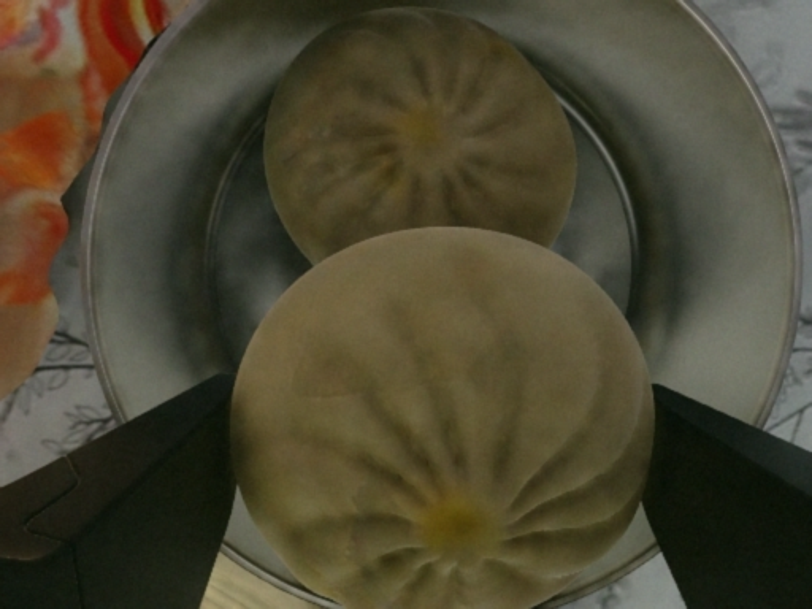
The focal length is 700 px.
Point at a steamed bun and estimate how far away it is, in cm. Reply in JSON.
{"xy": [411, 482], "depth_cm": 8.1}
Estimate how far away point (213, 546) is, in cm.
9.2
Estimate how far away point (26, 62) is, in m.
0.11
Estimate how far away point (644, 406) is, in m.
0.09
